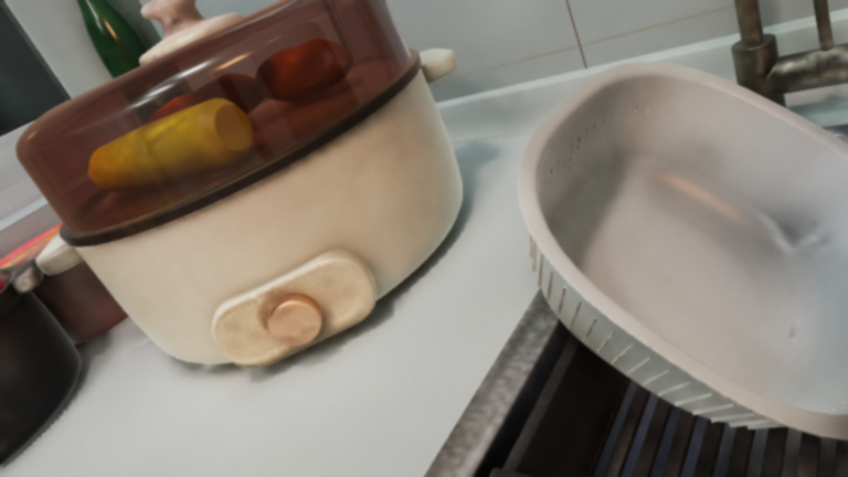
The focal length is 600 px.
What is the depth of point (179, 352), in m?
0.49
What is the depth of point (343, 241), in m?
0.44
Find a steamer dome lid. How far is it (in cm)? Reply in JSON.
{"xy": [134, 120], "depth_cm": 38.2}
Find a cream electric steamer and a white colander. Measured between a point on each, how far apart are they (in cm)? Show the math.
Cream electric steamer: at (335, 224), depth ≈ 43.4 cm
White colander: at (689, 260), depth ≈ 41.9 cm
Difference in the image plane ≈ 25.3 cm
Depth difference = 43.4 - 41.9 = 1.5 cm
Distance = √(difference in the image plane² + depth difference²) = √(25.3² + 1.5²) = 25.3 cm
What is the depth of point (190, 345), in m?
0.47
